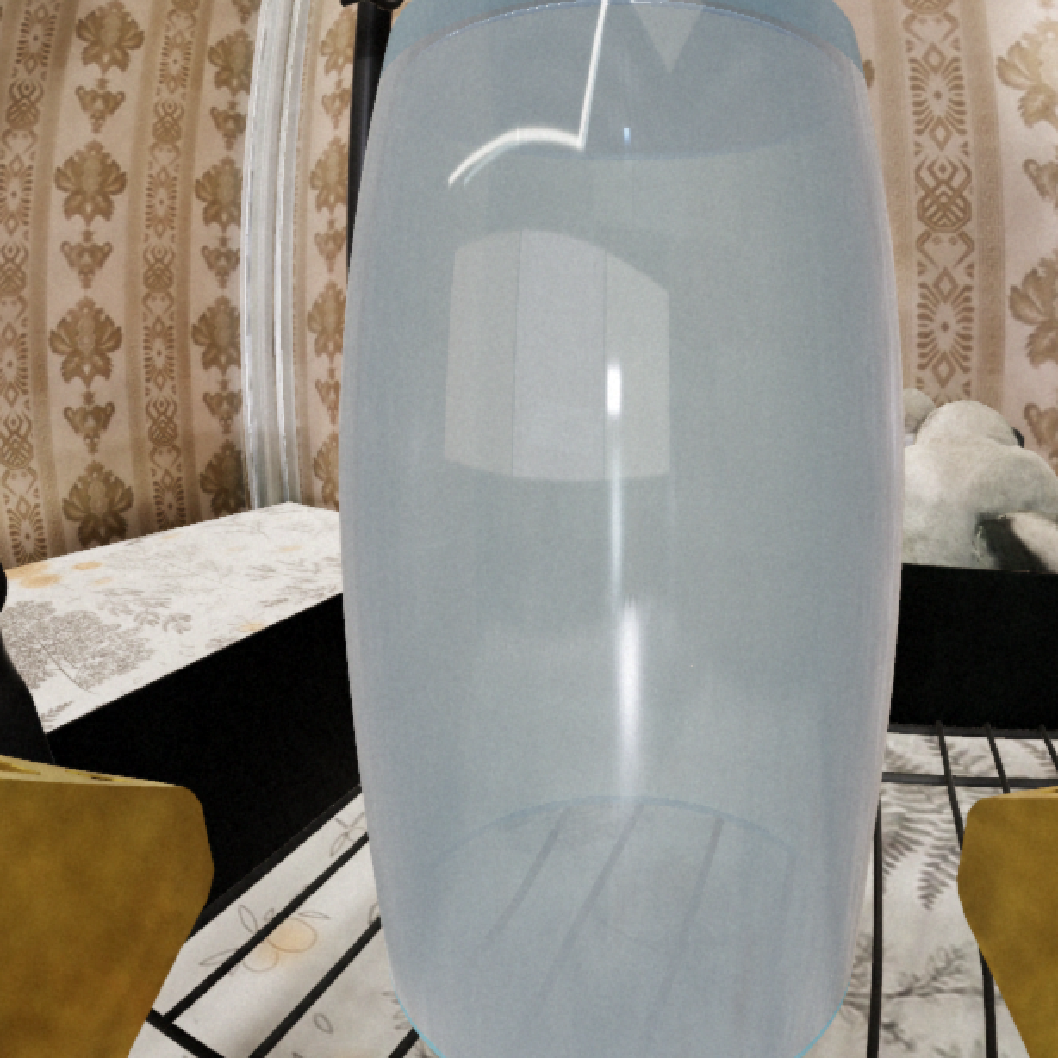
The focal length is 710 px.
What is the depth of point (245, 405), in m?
0.60
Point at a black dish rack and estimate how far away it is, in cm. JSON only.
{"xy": [236, 705], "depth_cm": 11.7}
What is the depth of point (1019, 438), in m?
0.29
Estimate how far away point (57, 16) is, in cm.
36.0
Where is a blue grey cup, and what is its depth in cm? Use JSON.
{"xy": [636, 702], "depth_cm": 6.0}
